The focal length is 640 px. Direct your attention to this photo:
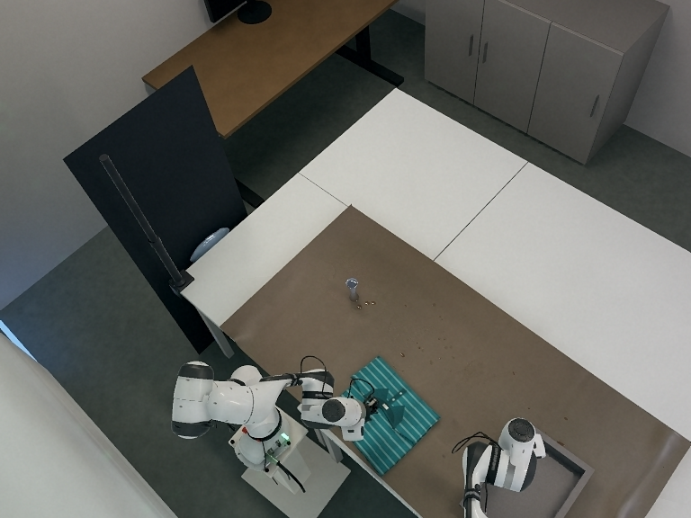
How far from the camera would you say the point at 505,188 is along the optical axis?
283.0 cm

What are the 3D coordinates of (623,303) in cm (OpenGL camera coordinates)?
(107.5, -17.3, -248.6)

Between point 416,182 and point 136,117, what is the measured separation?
49.51 inches

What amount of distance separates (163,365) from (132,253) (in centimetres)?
99.6

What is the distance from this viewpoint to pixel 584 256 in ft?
8.57

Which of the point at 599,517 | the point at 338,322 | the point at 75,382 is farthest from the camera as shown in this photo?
the point at 75,382

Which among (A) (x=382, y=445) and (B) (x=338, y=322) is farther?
(B) (x=338, y=322)

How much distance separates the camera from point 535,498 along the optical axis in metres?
2.13

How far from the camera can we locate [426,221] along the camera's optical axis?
2772 mm

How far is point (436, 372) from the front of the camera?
7.881 feet

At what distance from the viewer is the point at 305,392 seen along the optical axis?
6.617 ft

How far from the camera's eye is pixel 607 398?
7.522 feet

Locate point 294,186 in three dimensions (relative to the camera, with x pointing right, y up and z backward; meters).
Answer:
(-0.233, 0.332, -2.942)

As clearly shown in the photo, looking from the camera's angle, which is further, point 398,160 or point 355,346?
point 398,160

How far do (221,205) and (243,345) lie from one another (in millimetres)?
653

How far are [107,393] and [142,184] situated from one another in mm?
1409

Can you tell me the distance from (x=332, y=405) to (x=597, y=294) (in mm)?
1218

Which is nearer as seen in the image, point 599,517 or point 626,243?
point 599,517

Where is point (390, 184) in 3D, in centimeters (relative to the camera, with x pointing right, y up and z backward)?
(20.5, 33.5, -289.7)

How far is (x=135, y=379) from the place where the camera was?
3.32 meters

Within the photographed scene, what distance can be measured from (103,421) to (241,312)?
115.8 centimetres

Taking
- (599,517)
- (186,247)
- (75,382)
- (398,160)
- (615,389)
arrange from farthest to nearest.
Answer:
1. (75,382)
2. (398,160)
3. (186,247)
4. (615,389)
5. (599,517)

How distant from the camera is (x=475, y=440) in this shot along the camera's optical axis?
225.7 centimetres
